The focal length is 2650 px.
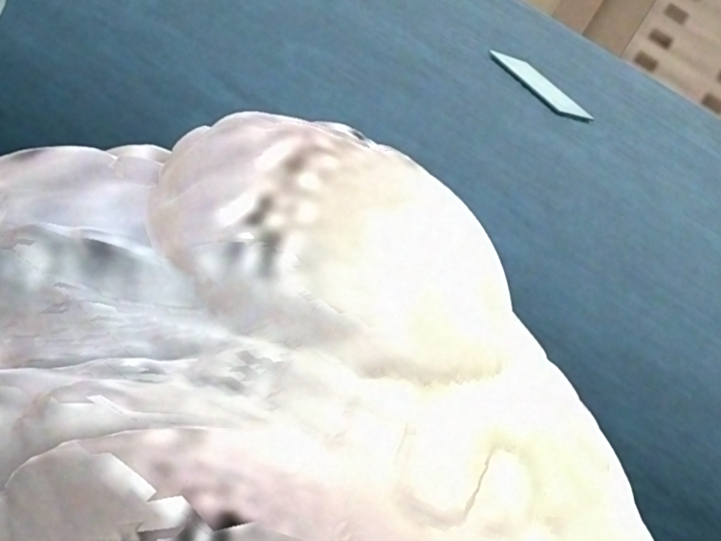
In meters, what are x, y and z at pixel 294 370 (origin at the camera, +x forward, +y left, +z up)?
(0.304, 0.008, -0.011)

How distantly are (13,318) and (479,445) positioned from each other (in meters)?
0.059

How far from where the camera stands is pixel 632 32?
134.1 centimetres

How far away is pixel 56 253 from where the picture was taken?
12.55 inches

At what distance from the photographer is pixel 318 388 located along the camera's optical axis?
0.303m

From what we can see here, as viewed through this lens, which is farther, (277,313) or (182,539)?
(277,313)

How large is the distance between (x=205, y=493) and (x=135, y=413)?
0.017m

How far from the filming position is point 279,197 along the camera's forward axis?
317mm

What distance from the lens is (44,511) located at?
29.5 cm

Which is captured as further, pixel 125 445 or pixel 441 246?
pixel 441 246

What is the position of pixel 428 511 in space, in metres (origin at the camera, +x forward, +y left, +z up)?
(0.299, -0.008, -0.027)

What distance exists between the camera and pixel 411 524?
11.73 inches

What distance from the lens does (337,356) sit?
306mm

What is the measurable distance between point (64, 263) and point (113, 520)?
0.043 m

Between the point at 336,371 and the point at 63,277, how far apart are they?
3.7cm

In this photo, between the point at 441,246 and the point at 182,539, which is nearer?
the point at 182,539

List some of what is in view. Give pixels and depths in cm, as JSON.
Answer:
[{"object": "small white rectangle", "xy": [517, 66], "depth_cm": 86.2}]

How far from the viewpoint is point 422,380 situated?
30.9cm
